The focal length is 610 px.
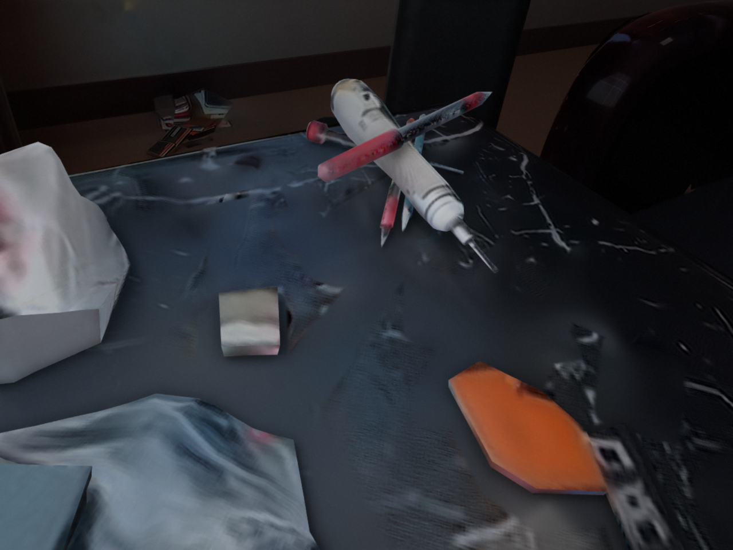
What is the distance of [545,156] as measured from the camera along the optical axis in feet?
2.523

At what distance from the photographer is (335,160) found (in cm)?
37.0

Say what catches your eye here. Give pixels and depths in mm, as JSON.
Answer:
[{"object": "electric screwdriver", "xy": [446, 205], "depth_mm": 373}, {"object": "flat orange polygon", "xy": [539, 443], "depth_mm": 276}, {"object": "small off-white block", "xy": [259, 321], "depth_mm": 310}]

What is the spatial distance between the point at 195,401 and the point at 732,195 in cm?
96.5

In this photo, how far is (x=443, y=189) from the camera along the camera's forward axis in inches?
14.96

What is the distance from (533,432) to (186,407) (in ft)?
0.516

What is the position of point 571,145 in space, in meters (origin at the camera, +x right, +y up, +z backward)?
(0.248, 0.157, -0.732)

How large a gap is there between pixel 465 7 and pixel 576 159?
0.268 meters

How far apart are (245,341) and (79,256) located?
92 mm

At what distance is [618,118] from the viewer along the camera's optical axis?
0.704 meters

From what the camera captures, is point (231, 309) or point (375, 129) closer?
point (231, 309)

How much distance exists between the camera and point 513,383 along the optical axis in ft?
0.997

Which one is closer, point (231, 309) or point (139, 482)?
point (139, 482)

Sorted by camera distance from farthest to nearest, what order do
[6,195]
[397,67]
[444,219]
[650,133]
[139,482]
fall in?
[397,67]
[650,133]
[444,219]
[6,195]
[139,482]

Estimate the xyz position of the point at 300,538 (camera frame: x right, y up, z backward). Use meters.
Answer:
(-0.024, -0.097, -0.223)

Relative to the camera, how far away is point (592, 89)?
0.702 metres

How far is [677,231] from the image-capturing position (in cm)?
85.2

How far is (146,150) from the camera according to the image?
1578mm
